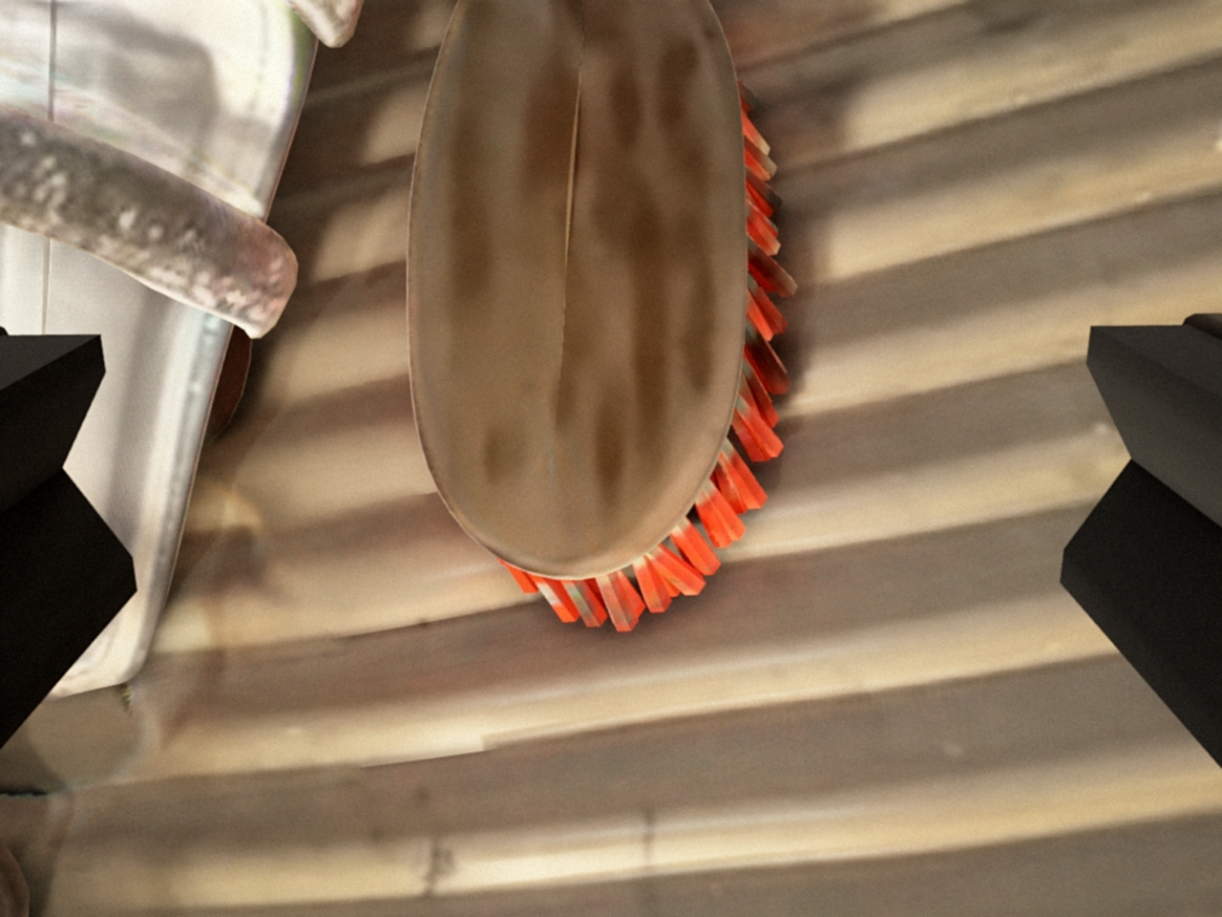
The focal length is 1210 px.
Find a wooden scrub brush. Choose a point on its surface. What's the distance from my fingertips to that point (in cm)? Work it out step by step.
Where the fingertips would meet: at (597, 416), depth ≈ 10.8 cm
Wooden scrub brush: at (528, 258), depth ≈ 21.3 cm
Forward = object depth − fingertip depth = 21.3 − 10.8 = 10.5 cm
Right of the fingertips ≈ -1.3 cm
Down from the fingertips ≈ -3.1 cm
Distance = √(forward² + right² + down²) = √(10.5² + (-1.3)² + (-3.1)²) = 11.0 cm
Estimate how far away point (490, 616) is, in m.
0.247
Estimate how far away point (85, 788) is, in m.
0.271
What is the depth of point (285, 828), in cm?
24.5
